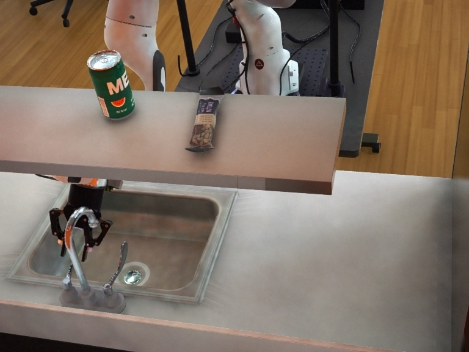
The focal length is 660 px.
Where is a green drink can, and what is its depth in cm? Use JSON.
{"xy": [106, 65], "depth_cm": 104.4}
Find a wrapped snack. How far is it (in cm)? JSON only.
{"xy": [198, 144], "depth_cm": 101.0}
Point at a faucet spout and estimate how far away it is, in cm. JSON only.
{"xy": [76, 214], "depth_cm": 134.5}
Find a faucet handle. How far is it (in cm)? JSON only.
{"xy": [124, 252], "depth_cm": 145.9}
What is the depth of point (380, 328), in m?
1.34
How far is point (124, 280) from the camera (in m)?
1.68
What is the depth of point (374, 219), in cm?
157.6
